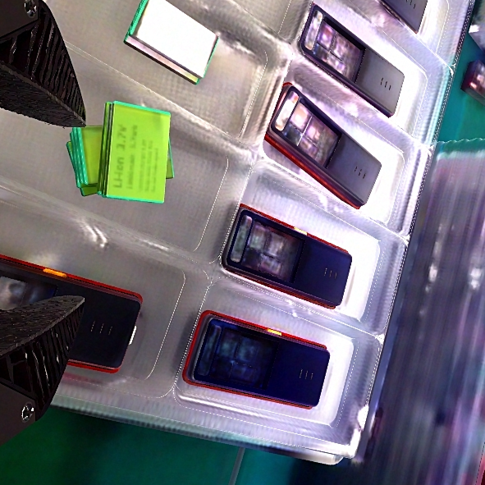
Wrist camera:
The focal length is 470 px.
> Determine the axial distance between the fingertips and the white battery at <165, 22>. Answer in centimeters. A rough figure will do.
approximately 13cm
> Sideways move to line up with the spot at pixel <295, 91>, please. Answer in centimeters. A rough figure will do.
8cm to the right
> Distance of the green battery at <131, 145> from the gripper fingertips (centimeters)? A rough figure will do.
approximately 9cm
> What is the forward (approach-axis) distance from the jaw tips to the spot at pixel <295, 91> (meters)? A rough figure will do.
approximately 0.19m
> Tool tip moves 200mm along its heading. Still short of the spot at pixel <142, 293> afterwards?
nope
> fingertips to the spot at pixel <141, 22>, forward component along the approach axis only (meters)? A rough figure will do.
approximately 0.12m
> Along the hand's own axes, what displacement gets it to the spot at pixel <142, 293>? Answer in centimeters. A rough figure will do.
2cm to the left; 5cm down; 12cm forward
